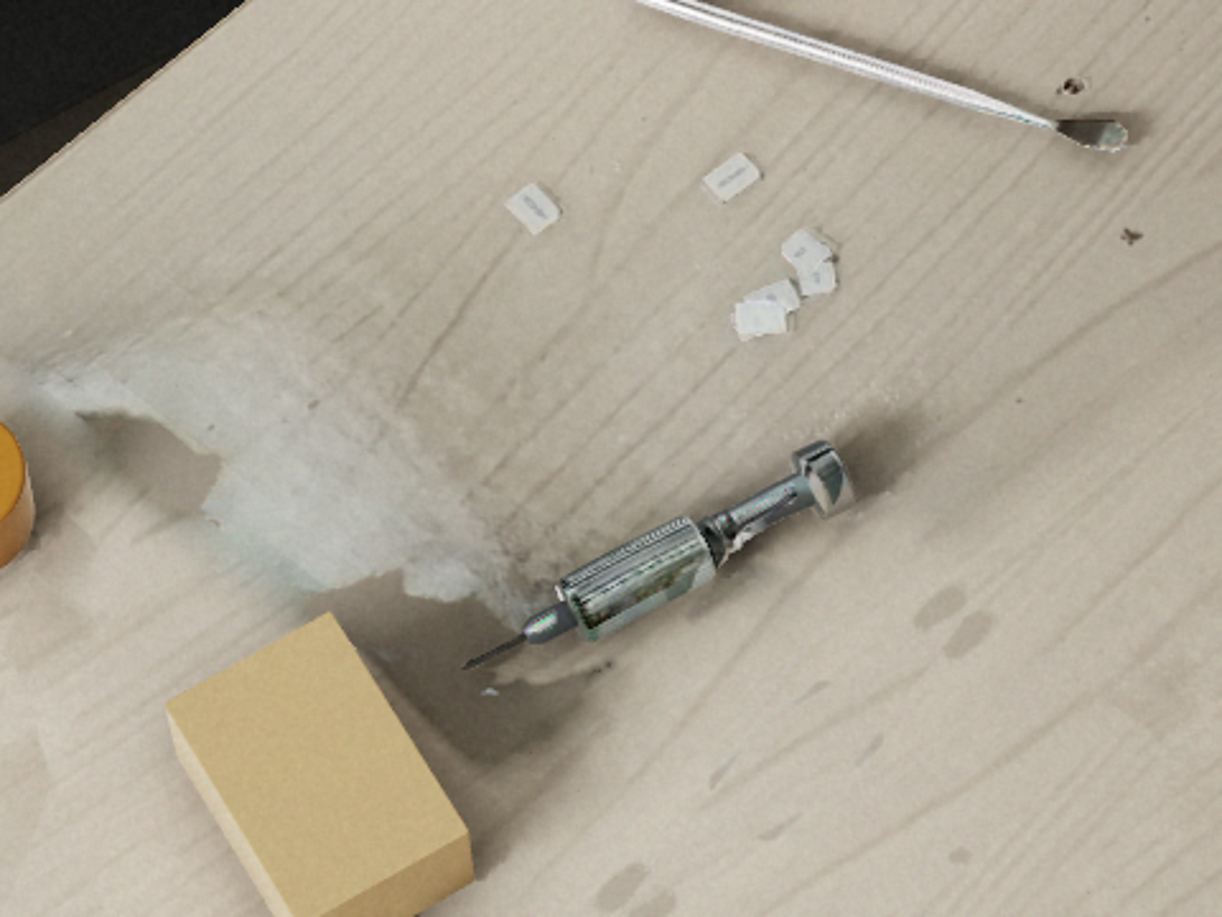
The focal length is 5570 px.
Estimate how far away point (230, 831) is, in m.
1.33
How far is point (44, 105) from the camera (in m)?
1.99
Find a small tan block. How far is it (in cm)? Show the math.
Pixel: (327, 816)
Endpoints: (231, 845), (409, 737)
Size in the image = sqrt((409 - 231)^2 + (845 - 737)^2) = 208 px
Real size ≈ 5.1 cm
Depth = focal length * real size / size in the image = 5570 * 5.1 / 208 = 136.6 cm
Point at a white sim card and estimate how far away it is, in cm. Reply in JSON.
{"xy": [538, 207], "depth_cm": 140.8}
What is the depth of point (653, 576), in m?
1.35
